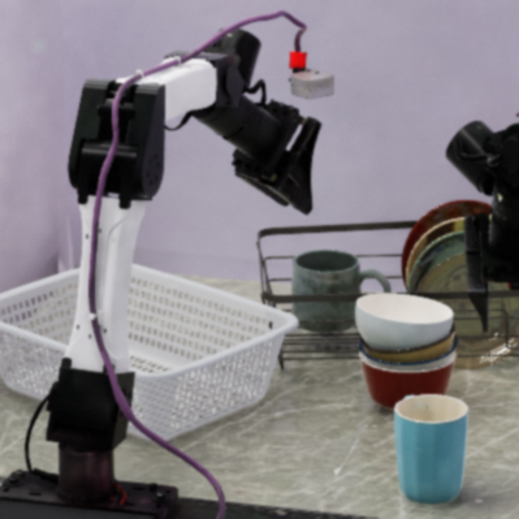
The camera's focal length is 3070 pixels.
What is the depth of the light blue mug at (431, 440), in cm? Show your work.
Physical span ~ 12.8 cm
Opposite edges: (431, 394), (431, 504)
Span in the image = 504 - 394 = 110 px
Depth = focal length * physical span / span in the image = 3070 * 12.8 / 110 = 357.2 cm
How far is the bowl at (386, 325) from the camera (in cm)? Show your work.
Physical span ~ 11.4 cm
Opposite edges: (356, 321), (452, 321)
Span in the image = 452 - 356 = 96 px
Depth = focal length * physical span / span in the image = 3070 * 11.4 / 96 = 364.6 cm
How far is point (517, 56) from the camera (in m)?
3.97
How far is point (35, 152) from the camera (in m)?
4.10
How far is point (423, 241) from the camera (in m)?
3.92
